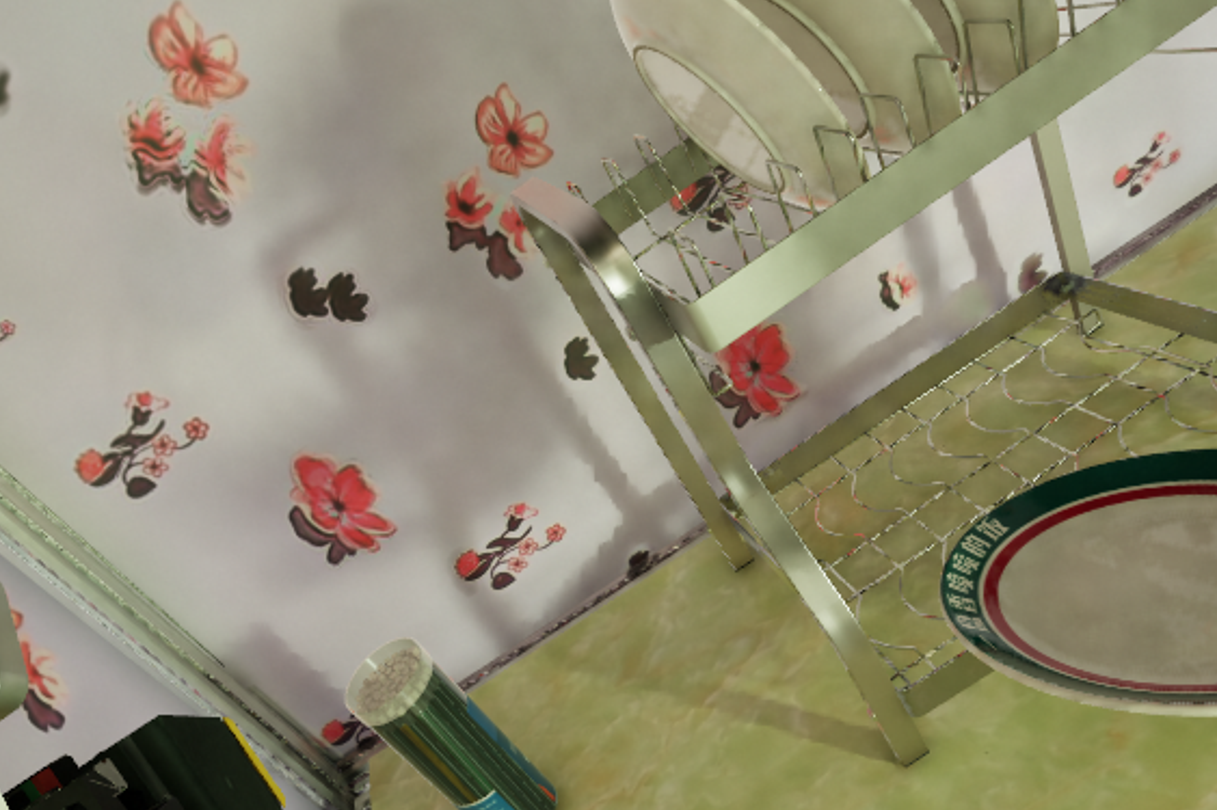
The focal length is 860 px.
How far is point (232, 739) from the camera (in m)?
0.272
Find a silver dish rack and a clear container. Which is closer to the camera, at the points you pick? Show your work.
Silver dish rack: at (1168, 5), depth ≈ 40.8 cm
Clear container: at (465, 778), depth ≈ 65.3 cm
Comparison: 40.8 < 65.3
Answer: silver dish rack
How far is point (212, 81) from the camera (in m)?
0.645
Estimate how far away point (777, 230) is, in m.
0.786
